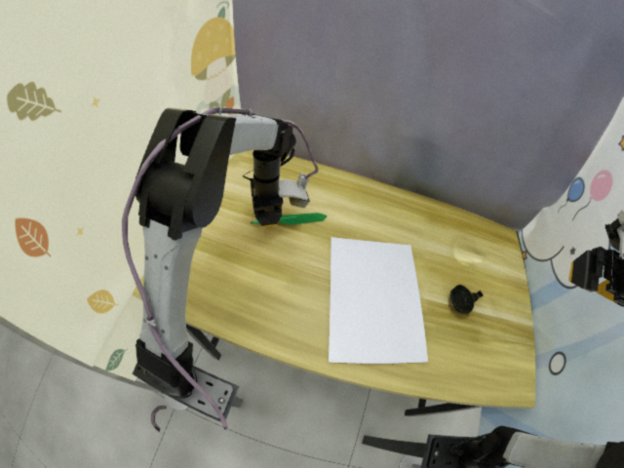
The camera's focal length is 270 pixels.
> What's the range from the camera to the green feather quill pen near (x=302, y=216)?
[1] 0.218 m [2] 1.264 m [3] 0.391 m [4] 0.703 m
4
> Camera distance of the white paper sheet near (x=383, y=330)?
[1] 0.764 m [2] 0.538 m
2
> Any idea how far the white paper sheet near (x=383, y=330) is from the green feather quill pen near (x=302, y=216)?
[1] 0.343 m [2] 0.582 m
1
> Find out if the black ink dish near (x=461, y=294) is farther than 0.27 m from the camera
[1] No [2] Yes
2
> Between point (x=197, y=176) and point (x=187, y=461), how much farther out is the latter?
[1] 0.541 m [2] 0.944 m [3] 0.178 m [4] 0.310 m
1
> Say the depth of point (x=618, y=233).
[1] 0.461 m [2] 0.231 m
2
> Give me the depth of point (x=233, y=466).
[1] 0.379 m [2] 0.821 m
2
